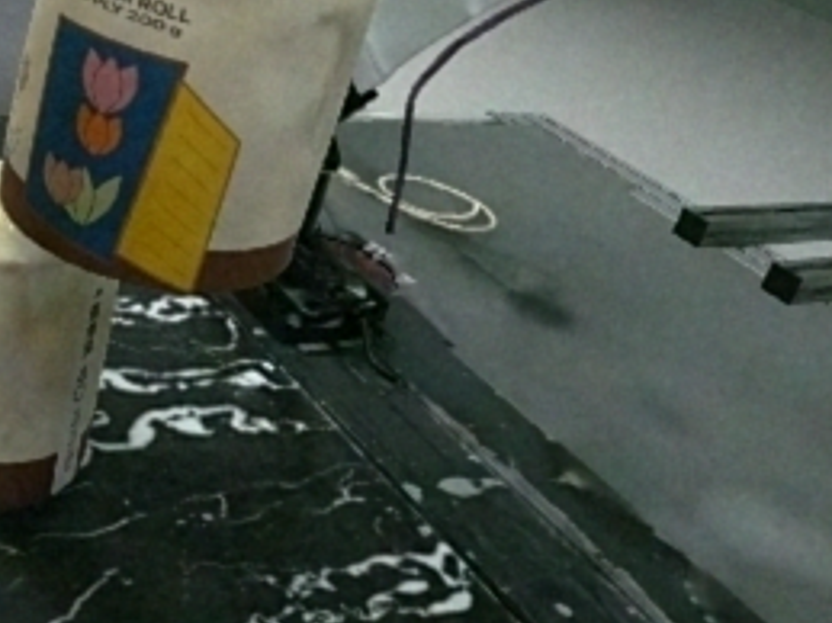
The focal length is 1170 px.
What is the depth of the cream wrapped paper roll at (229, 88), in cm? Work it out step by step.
Actual size ~ 10.4 cm
Opposite edges: (32, 22), (336, 124)
Apparent size = sqrt((336 - 32)**2 + (124 - 22)**2) = 321 px
Distance = focal length * actual size / apparent size = 1170 * 10.4 / 321 = 37.9 cm
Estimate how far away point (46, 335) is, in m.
0.46
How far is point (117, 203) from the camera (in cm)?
37.4
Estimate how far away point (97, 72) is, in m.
0.36
